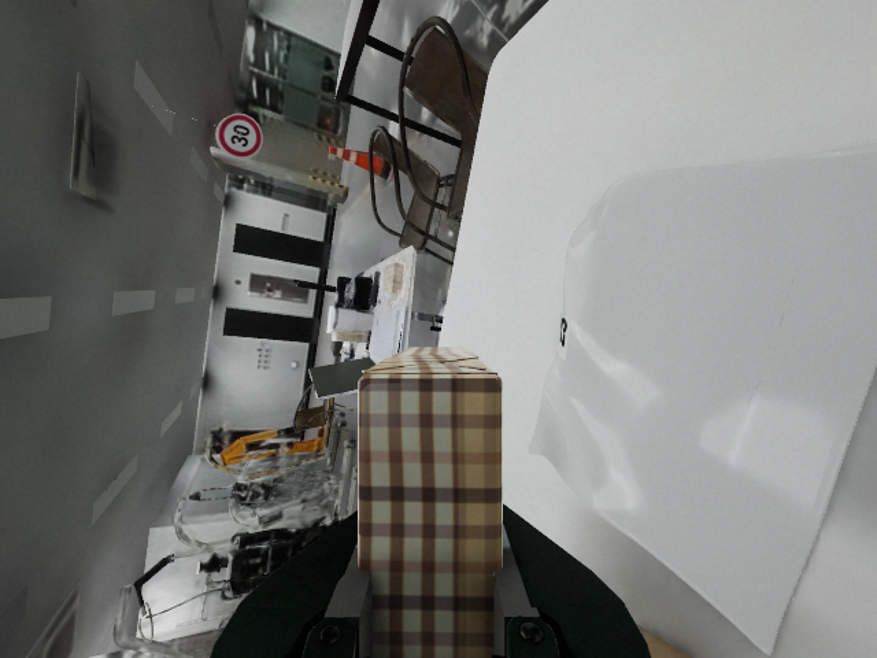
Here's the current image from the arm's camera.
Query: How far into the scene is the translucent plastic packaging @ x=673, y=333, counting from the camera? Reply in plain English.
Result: Looks like 25 cm.
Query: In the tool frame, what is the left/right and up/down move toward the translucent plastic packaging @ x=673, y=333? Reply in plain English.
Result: Move the gripper 18 cm right and 6 cm up.
